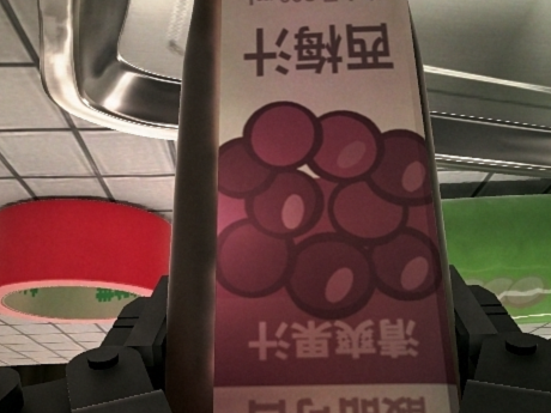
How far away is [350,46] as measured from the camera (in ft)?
0.462

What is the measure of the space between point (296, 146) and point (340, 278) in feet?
0.091

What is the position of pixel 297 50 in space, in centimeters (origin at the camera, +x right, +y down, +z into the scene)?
(0.5, -3.2, 14.1)

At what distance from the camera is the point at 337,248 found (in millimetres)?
123

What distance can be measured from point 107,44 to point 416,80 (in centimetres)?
11.3

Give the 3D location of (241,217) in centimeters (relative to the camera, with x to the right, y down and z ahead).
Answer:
(-0.6, 0.2, 12.6)

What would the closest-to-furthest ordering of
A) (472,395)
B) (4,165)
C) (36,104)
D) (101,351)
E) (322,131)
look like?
(472,395) < (101,351) < (322,131) < (36,104) < (4,165)

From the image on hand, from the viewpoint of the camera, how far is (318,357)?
0.115 m

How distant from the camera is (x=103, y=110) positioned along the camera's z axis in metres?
0.232

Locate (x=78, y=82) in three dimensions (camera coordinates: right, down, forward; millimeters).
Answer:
(-62, -39, 215)

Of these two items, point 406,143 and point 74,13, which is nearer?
point 406,143

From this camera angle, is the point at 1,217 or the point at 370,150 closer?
the point at 370,150

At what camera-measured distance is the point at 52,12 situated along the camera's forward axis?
183 millimetres

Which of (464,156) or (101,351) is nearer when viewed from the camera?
(101,351)

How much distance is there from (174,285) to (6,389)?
3.3 cm

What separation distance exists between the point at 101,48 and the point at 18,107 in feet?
0.227

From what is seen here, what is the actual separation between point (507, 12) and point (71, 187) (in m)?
0.220

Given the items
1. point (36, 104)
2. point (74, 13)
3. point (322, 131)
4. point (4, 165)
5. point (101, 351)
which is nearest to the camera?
point (101, 351)

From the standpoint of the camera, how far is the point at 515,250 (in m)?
0.325

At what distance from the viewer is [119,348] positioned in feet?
0.381

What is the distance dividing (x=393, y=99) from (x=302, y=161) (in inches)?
0.90

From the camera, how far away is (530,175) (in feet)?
0.975

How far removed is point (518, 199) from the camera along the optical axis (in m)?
0.347
